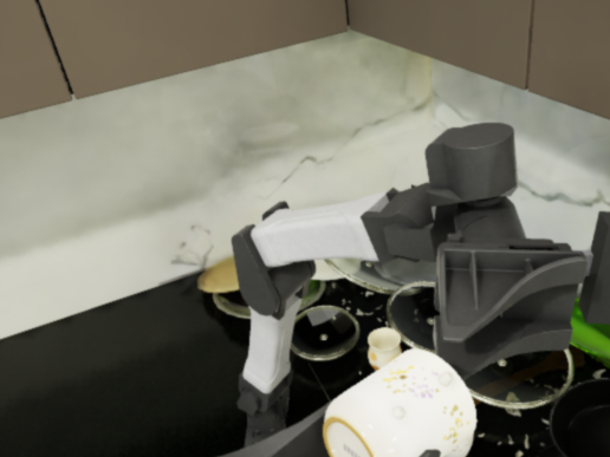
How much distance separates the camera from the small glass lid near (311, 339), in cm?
The small glass lid near (311, 339) sits about 112.8 cm away.
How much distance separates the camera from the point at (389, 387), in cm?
The point at (389, 387) sits about 31.9 cm away.
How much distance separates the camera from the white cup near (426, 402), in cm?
The white cup near (426, 402) sits about 31.5 cm away.
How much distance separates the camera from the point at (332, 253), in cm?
The point at (332, 253) sits about 62.8 cm away.
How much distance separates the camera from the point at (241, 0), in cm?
The point at (241, 0) sits about 85.2 cm away.
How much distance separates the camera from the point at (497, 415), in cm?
The point at (497, 415) sits about 95.1 cm away.
